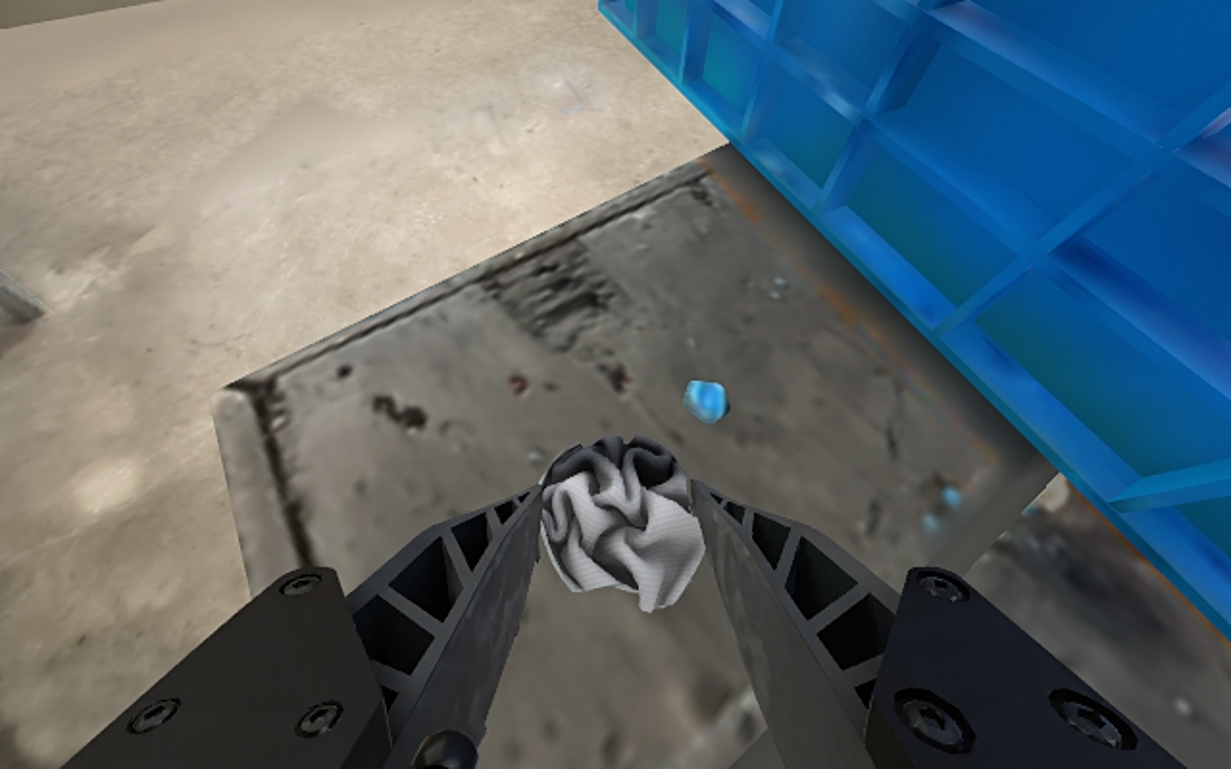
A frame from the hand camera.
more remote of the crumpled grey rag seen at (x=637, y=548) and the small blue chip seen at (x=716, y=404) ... The small blue chip
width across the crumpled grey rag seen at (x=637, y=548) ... 0.043 meters
